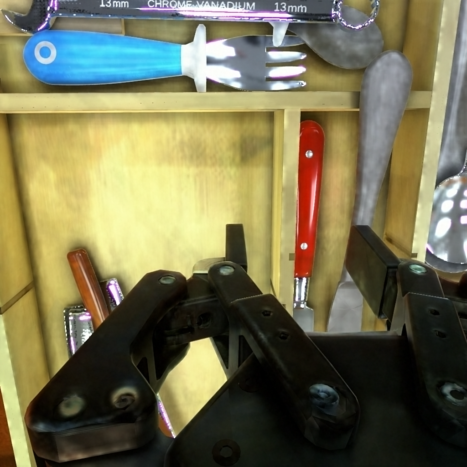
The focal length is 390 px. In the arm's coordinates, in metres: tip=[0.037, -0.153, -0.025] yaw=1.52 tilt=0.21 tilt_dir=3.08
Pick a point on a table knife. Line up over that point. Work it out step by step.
Table knife: at (379, 123)
Spot straight below the gripper: (287, 236)
Offset right in the image ≈ 0.036 m
Offset up in the image ≈ 0.053 m
Image right, in the arm's axes = (cos(yaw), sin(yaw)) = (cos(1.52), sin(1.52)) = (0.051, 0.999)
Image up, in the arm's axes = (-sin(yaw), cos(yaw)) = (-0.999, 0.051)
Move = offset right × image right + offset up × image up = 0.036 × (0.051, 0.999) + 0.053 × (-0.999, 0.051) = (-0.051, 0.039) m
Goal = tip + move = (0.037, -0.153) + (-0.051, 0.039) = (-0.014, -0.114) m
Distance to move = √((-0.051)² + 0.039²) = 0.064 m
Lined up to begin with (within 0.02 m)? 0.064 ≥ 0.02, so no
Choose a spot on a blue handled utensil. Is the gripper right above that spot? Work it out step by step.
Blue handled utensil: at (237, 62)
Spot straight below the gripper: (287, 236)
Offset right in the image ≈ -0.023 m
Offset up in the image ≈ 0.083 m
Image right, in the arm's axes = (cos(yaw), sin(yaw)) = (cos(1.52), sin(1.52)) = (0.051, 0.999)
Image up, in the arm's axes = (-sin(yaw), cos(yaw)) = (-0.999, 0.051)
Move = offset right × image right + offset up × image up = -0.023 × (0.051, 0.999) + 0.083 × (-0.999, 0.051) = (-0.084, -0.019) m
Goal = tip + move = (0.037, -0.153) + (-0.084, -0.019) = (-0.047, -0.172) m
Distance to move = √((-0.084)² + (-0.019)²) = 0.086 m
Lined up (within 0.02 m)? 0.086 ≥ 0.02, so no
